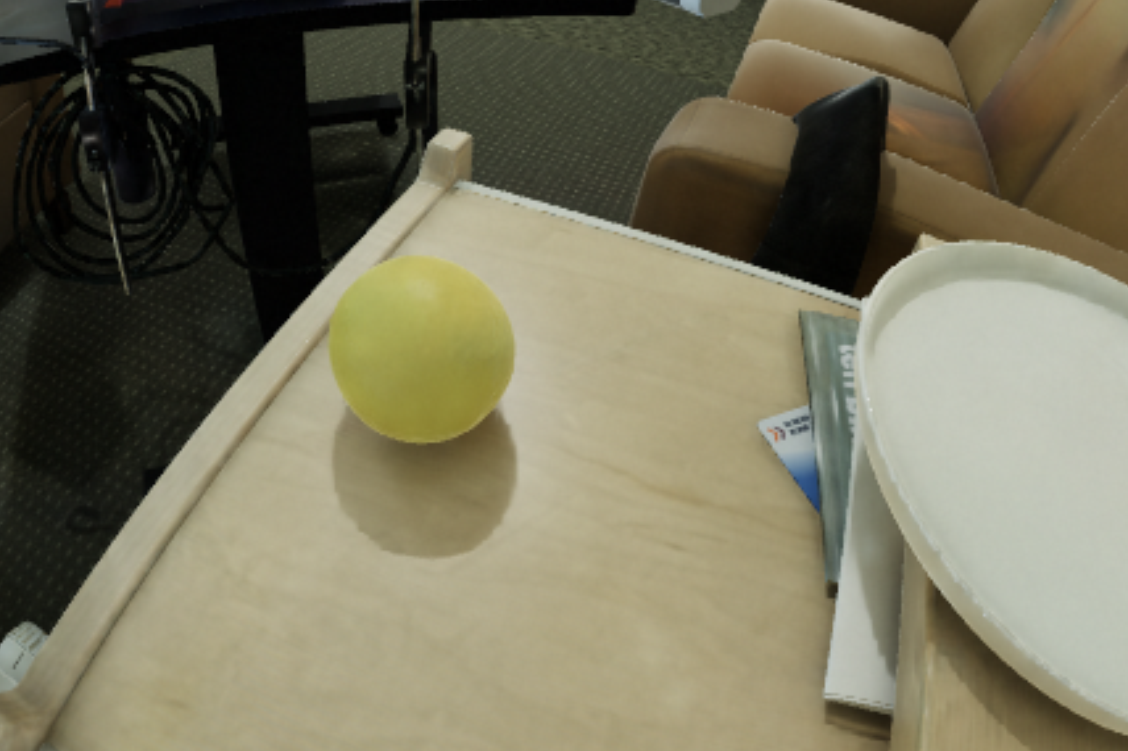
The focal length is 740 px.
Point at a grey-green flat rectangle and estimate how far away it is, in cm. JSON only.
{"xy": [831, 436], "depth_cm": 30.6}
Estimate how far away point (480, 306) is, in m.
0.256
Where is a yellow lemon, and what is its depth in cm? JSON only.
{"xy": [420, 333], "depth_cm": 23.9}
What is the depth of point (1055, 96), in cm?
107.3
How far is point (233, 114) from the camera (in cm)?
56.9
